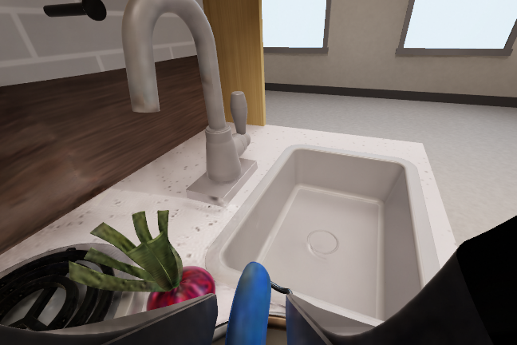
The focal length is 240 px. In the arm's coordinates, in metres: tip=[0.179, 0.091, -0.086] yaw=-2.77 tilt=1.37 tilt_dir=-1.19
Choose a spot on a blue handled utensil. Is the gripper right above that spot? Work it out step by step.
Blue handled utensil: pixel (249, 295)
Spot straight below the gripper: (252, 311)
Error right in the picture ~ -0.002 m
Error up in the picture ~ 0.007 m
Picture right, in the arm's axes = (cos(yaw), sin(yaw)) = (cos(-2.77), sin(-2.77)) = (-0.932, -0.363)
Picture up, in the arm's axes = (-sin(yaw), cos(yaw)) = (0.363, -0.932)
Move = error right * picture right + error up * picture up = -0.002 * (-0.932, -0.363) + 0.007 * (0.363, -0.932) = (0.004, -0.006) m
Goal = tip + move = (0.179, 0.091) + (0.004, -0.006) = (0.183, 0.085) m
Distance to move = sqrt(0.004**2 + (-0.006)**2) = 0.007 m
Lined up (within 0.02 m)? 0.007 < 0.02, so yes
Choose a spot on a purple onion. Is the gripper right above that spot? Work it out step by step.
Purple onion: pixel (157, 255)
Spot straight below the gripper: (252, 311)
Error right in the picture ~ -0.046 m
Error up in the picture ~ 0.019 m
Picture right, in the arm's axes = (cos(yaw), sin(yaw)) = (cos(-2.77), sin(-2.77)) = (-0.932, -0.363)
Picture up, in the arm's axes = (-sin(yaw), cos(yaw)) = (0.363, -0.932)
Move = error right * picture right + error up * picture up = -0.046 * (-0.932, -0.363) + 0.019 * (0.363, -0.932) = (0.050, -0.001) m
Goal = tip + move = (0.179, 0.091) + (0.050, -0.001) = (0.229, 0.090) m
Distance to move = sqrt(0.050**2 + (-0.001)**2) = 0.050 m
Lined up (within 0.02 m)? 0.050 >= 0.02, so no
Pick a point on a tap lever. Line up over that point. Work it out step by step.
Tap lever: pixel (236, 97)
Spot straight below the gripper: (252, 311)
Error right in the picture ~ -0.033 m
Error up in the picture ~ 0.235 m
Picture right, in the arm's axes = (cos(yaw), sin(yaw)) = (cos(-2.77), sin(-2.77)) = (-0.932, -0.363)
Picture up, in the arm's axes = (-sin(yaw), cos(yaw)) = (0.363, -0.932)
Move = error right * picture right + error up * picture up = -0.033 * (-0.932, -0.363) + 0.235 * (0.363, -0.932) = (0.116, -0.207) m
Goal = tip + move = (0.179, 0.091) + (0.116, -0.207) = (0.295, -0.116) m
Distance to move = sqrt(0.116**2 + (-0.207)**2) = 0.237 m
Lined up before moving (within 0.02 m)? 0.237 >= 0.02, so no
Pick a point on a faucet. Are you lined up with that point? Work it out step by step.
Faucet: pixel (146, 89)
Spot straight below the gripper: (252, 311)
Error right in the picture ~ -0.078 m
Error up in the picture ~ 0.115 m
Picture right, in the arm's axes = (cos(yaw), sin(yaw)) = (cos(-2.77), sin(-2.77)) = (-0.932, -0.363)
Picture up, in the arm's axes = (-sin(yaw), cos(yaw)) = (0.363, -0.932)
Move = error right * picture right + error up * picture up = -0.078 * (-0.932, -0.363) + 0.115 * (0.363, -0.932) = (0.114, -0.079) m
Goal = tip + move = (0.179, 0.091) + (0.114, -0.079) = (0.293, 0.012) m
Distance to move = sqrt(0.114**2 + (-0.079)**2) = 0.139 m
Lined up (within 0.02 m)? 0.139 >= 0.02, so no
